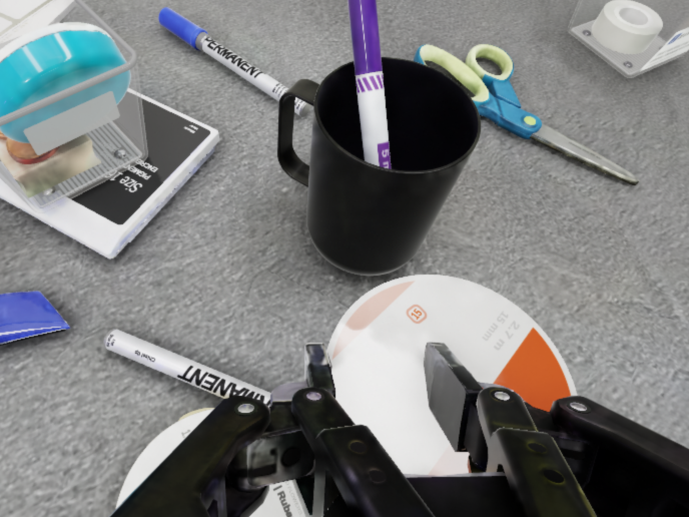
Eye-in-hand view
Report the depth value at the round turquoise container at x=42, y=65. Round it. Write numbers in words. Twenty-one centimetres
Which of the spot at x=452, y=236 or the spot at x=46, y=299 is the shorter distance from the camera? The spot at x=46, y=299
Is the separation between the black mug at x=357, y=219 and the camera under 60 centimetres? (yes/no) Yes
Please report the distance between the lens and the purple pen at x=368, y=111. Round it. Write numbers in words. Twenty-five centimetres
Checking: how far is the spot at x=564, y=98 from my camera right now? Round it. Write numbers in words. Forty-three centimetres
